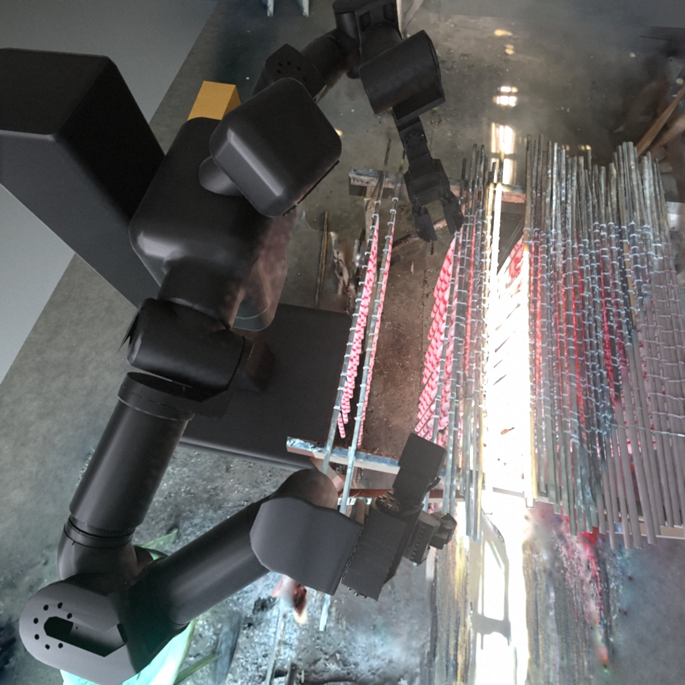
**Tell me whether the point at (267, 239) is closer to the camera than the grey rod near (432, 354). Answer yes or no.**
yes

**What's the depth of the point at (602, 325) in this frame in mm?**
887 mm

**how far past the point at (16, 81) is the point at (618, 253), depth-wise
Measure in mm.**
511 mm

**Depth to the point at (83, 654), please. Measure in mm.**
370 mm

**Depth to the point at (259, 143), please. Measure in mm.**
395 mm

**How far off is the point at (157, 459) from whoever took this picture in mm?**
449 mm

**What is the Euclidean distance between the point at (83, 654) and the grey rod near (432, 354) in mm?**
883 mm

**How far apart are the point at (618, 253) and the point at (16, 81) in real space, point to point in mm?**
1197 mm

